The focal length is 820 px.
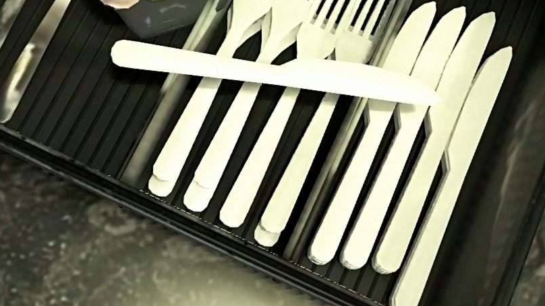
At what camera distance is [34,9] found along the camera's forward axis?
1.445 ft

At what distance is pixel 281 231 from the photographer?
0.43 metres

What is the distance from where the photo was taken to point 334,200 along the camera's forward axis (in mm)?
418

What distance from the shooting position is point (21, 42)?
435 millimetres

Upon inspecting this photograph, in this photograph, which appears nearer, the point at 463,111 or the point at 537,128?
the point at 537,128

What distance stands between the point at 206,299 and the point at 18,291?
0.09 metres

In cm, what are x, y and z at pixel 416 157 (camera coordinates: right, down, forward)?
(7.8, 0.2, 44.5)

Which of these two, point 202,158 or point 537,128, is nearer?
point 537,128

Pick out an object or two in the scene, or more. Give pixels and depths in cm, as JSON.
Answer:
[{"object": "disposable fork", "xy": [239, 201], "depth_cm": 41.5}, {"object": "disposable knife", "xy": [464, 133], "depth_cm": 43.4}]

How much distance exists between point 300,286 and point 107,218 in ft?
0.41

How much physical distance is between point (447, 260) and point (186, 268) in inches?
5.37

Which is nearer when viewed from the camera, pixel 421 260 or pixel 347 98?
pixel 421 260

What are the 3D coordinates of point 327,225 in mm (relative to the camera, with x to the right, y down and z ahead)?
(28, 37, 415)

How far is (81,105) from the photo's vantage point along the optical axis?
1.415 ft

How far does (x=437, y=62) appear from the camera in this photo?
1.451 feet

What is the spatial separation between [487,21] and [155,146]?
19.4 centimetres

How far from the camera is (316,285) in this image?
0.35 metres

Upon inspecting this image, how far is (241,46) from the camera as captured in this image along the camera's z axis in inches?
17.66
